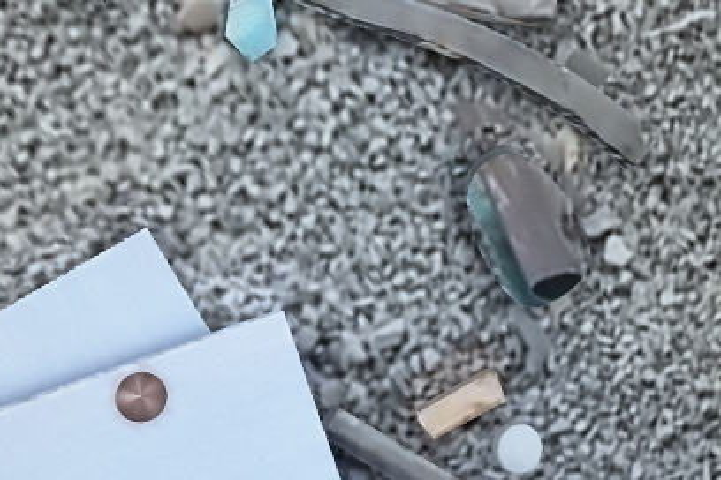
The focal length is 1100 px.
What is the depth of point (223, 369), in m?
0.63
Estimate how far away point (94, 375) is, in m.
0.62
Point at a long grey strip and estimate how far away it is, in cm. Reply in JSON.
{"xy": [569, 105], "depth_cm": 70.8}
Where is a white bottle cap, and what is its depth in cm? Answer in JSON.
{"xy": [511, 454], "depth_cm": 69.8}
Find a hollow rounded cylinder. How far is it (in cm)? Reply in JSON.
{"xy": [508, 223], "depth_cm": 68.5}
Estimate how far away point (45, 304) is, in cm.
62.7
